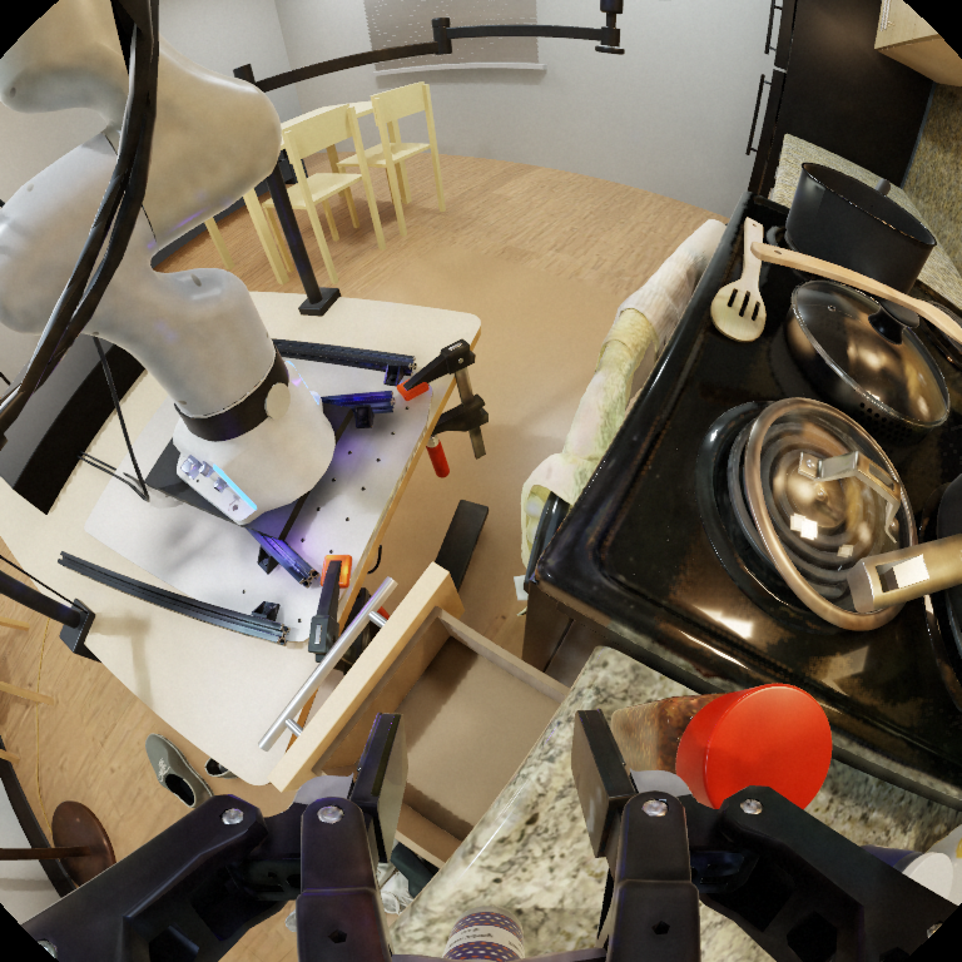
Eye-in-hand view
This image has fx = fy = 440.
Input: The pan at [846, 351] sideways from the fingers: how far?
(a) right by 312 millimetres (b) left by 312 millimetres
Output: a
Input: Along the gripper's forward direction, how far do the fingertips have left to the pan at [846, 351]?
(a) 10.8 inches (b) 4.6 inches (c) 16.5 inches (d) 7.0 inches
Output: d
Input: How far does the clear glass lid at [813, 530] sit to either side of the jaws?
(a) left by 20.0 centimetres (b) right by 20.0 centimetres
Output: b
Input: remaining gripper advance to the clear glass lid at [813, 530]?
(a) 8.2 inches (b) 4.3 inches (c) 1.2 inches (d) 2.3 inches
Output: b
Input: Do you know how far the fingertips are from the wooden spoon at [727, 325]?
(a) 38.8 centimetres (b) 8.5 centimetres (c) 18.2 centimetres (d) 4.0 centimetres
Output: a
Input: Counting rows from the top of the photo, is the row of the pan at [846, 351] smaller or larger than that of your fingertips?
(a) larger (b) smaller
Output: b
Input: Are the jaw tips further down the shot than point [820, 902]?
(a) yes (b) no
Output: b
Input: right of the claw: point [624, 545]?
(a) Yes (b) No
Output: a
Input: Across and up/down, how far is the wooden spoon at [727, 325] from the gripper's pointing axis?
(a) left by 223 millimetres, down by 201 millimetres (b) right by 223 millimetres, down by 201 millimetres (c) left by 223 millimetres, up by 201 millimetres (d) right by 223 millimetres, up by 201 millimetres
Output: d
